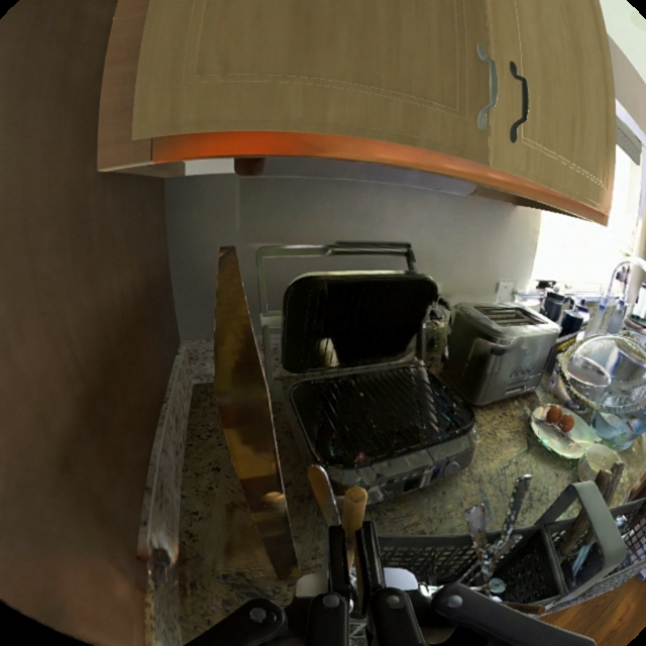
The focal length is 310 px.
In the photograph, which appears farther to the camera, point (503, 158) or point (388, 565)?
point (503, 158)

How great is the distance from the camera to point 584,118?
32.3 cm

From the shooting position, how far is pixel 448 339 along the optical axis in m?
0.703

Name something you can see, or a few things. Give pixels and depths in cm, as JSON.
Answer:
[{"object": "silver utensil", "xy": [479, 525], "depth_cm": 22.3}, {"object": "dark cylindrical container", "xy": [553, 306], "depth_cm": 74.9}, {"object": "silver toaster", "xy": [517, 346], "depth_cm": 56.7}, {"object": "black open contact grill", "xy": [374, 408], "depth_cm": 50.6}, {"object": "glass dish", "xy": [604, 357], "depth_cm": 51.6}, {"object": "long brown slab", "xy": [242, 431], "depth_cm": 16.7}]

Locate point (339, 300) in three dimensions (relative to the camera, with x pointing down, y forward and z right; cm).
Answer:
(-3.7, 50.0, 2.7)

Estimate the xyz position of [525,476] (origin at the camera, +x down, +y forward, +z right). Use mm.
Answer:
(139, 209, 183)

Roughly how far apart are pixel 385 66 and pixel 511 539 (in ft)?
1.709

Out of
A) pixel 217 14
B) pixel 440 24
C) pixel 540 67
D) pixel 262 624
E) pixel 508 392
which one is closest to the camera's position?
pixel 262 624

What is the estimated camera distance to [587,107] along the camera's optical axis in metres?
0.314

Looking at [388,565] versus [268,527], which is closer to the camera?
[268,527]

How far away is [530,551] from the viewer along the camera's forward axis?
0.222 metres

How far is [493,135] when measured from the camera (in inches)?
12.14

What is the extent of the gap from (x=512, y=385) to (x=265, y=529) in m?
0.637

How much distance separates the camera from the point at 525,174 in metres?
0.338

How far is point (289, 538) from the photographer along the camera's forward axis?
23.8 cm

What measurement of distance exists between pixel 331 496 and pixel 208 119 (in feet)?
1.166

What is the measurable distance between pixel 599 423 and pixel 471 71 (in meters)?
0.712

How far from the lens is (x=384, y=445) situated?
1.377 feet
